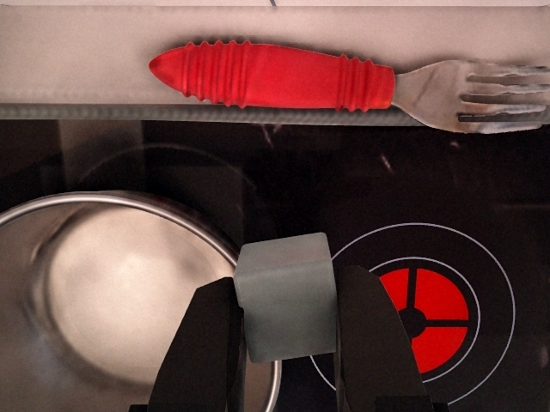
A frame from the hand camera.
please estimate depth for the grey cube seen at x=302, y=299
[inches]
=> 5.1 inches
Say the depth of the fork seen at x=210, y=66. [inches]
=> 7.7 inches
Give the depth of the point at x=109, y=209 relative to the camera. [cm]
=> 21.7 centimeters
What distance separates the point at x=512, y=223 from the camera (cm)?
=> 21.6 centimeters
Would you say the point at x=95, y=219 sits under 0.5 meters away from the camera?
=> yes
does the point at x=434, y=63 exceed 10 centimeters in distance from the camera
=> yes
